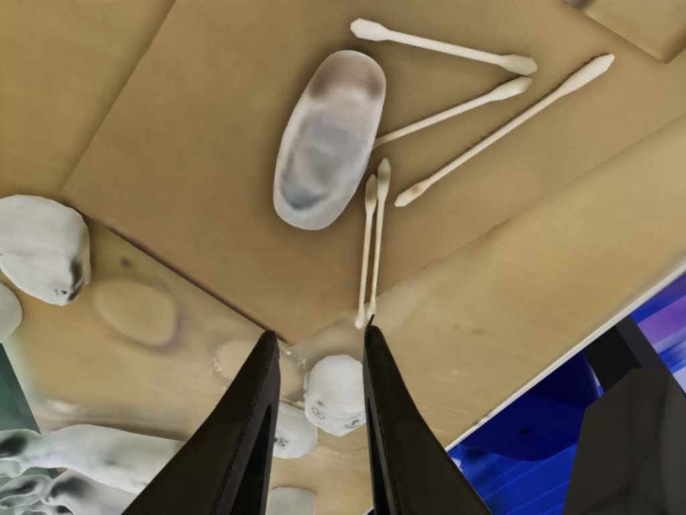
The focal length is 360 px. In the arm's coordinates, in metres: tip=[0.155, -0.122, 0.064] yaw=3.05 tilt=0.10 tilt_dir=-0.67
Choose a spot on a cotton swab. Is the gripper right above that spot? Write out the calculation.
Cotton swab: pixel (383, 189)
Spot straight below the gripper: (338, 233)
Offset right in the image ≈ 0.017 m
Offset up in the image ≈ 0.025 m
Image right, in the arm's axes = (cos(yaw), sin(yaw)) = (cos(3.05), sin(3.05)) = (-0.996, 0.091)
Image up, in the arm's axes = (-sin(yaw), cos(yaw)) = (-0.091, -0.996)
Move = offset right * image right + offset up * image up = 0.017 * (-0.996, 0.091) + 0.025 * (-0.091, -0.996) = (-0.019, -0.023) m
Goal = tip + move = (0.155, -0.122) + (-0.019, -0.023) = (0.136, -0.145) m
Distance to move = sqrt((-0.019)^2 + (-0.023)^2) = 0.030 m
Lined up (within 0.02 m)? 0.030 >= 0.02, so no
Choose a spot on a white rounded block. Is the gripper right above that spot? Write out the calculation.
White rounded block: pixel (327, 383)
Spot straight below the gripper: (338, 233)
Offset right in the image ≈ -0.007 m
Offset up in the image ≈ -0.101 m
Image right, in the arm's axes = (cos(yaw), sin(yaw)) = (cos(3.05), sin(3.05)) = (-0.996, 0.091)
Image up, in the arm's axes = (-sin(yaw), cos(yaw)) = (-0.091, -0.996)
Move = offset right * image right + offset up * image up = -0.007 * (-0.996, 0.091) + (-0.101) * (-0.091, -0.996) = (0.016, 0.100) m
Goal = tip + move = (0.155, -0.122) + (0.016, 0.100) = (0.171, -0.022) m
Distance to move = sqrt(0.016^2 + 0.100^2) = 0.101 m
Lined up (within 0.02 m)? 0.101 >= 0.02, so no
